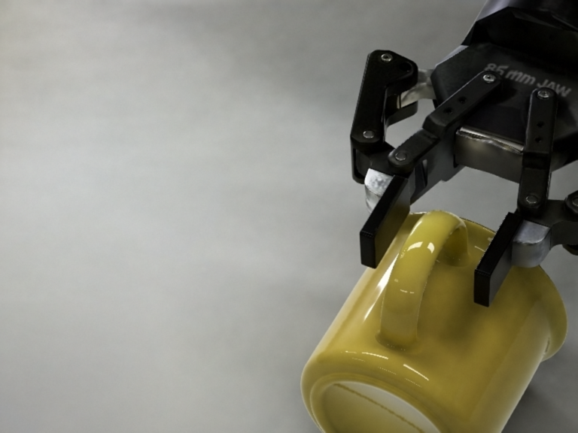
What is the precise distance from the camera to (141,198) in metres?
1.054

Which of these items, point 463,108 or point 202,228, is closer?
point 463,108

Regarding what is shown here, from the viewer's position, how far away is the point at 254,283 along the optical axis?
0.997 meters

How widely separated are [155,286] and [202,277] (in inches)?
0.93

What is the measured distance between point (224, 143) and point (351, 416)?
252 millimetres

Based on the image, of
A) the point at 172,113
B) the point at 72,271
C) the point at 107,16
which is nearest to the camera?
the point at 72,271

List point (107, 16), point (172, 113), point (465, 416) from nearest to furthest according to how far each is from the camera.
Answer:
1. point (465, 416)
2. point (172, 113)
3. point (107, 16)

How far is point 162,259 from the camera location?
40.07 inches

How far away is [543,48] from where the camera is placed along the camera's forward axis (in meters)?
0.886

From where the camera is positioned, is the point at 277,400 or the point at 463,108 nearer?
the point at 463,108

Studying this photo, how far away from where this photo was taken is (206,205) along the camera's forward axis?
104.3cm

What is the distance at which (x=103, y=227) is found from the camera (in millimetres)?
1041

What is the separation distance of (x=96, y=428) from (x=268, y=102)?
0.239m

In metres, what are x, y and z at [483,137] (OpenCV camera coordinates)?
(0.083, -0.034, 0.866)

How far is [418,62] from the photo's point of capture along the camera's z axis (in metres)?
1.108

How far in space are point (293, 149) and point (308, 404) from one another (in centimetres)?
22.3

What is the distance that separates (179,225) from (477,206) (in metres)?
0.153

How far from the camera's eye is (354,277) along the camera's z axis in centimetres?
99.1

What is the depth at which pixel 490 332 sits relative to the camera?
850 millimetres

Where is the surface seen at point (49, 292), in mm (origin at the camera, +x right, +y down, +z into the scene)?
(-120, 38, 1011)

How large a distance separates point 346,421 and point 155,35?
0.356 m

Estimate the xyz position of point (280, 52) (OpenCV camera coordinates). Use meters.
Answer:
(-0.005, -0.092, 1.129)

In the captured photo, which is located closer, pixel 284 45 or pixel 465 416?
pixel 465 416
